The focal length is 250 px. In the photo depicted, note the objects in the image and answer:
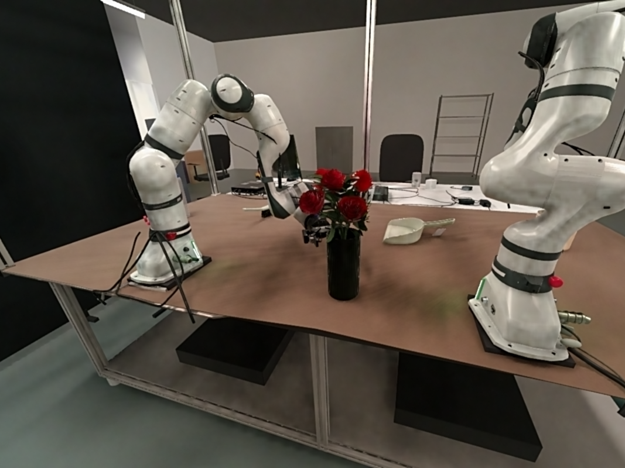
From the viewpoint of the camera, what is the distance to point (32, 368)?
5.050ft

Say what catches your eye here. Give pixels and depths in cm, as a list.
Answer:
- dustpan [409, 235]: 102.4 cm

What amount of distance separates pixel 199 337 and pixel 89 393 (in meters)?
0.579

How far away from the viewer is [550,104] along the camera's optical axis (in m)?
0.446

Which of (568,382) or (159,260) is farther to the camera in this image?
(159,260)

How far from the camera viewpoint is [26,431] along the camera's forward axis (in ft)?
3.998

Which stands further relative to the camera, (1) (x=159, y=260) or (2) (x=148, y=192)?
(1) (x=159, y=260)

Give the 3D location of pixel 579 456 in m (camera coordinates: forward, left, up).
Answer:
(0.802, -0.940, -0.781)

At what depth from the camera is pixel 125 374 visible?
4.298 feet

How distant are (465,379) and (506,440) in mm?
220

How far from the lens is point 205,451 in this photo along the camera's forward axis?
106.4 cm

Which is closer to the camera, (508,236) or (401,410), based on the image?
(508,236)

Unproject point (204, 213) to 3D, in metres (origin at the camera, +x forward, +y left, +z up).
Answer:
(1.575, 0.628, 0.120)

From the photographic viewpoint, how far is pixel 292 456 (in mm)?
1010

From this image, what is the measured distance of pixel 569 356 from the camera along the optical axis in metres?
0.484

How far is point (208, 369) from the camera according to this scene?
1.271m

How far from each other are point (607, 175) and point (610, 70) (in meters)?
0.182

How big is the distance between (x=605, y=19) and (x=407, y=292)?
27.11 inches
